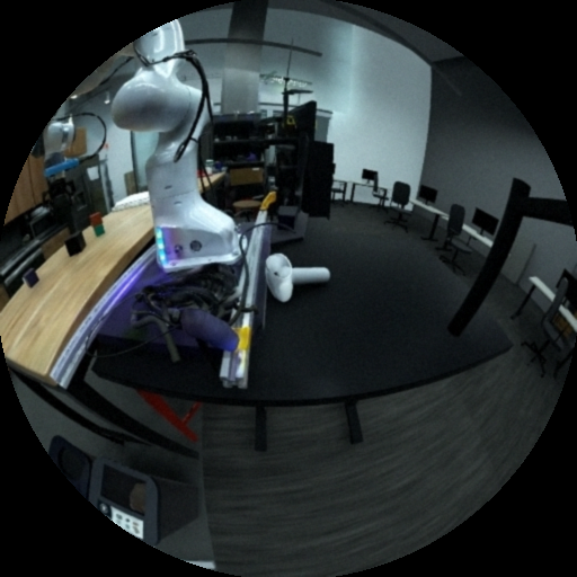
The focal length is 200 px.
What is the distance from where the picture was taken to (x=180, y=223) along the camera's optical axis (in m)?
0.331

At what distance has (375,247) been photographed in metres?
0.562

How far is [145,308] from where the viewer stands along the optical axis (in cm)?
27.7

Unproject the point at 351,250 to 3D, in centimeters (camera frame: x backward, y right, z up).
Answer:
(-52.9, 17.2, 10.4)

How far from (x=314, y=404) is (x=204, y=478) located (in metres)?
1.067

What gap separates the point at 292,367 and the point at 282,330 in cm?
6.6

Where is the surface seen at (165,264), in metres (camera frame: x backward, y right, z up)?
(-0.358, -0.253, 0.050)

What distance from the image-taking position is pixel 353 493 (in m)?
0.624

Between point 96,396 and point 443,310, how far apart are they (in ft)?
2.615

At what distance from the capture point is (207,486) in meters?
0.618

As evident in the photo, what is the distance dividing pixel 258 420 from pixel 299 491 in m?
0.470

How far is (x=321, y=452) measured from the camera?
0.840m

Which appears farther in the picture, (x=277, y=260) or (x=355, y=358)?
(x=277, y=260)

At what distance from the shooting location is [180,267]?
1.164 feet

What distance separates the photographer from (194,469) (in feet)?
2.237

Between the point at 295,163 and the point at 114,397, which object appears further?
the point at 295,163

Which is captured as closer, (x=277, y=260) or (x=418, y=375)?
(x=418, y=375)
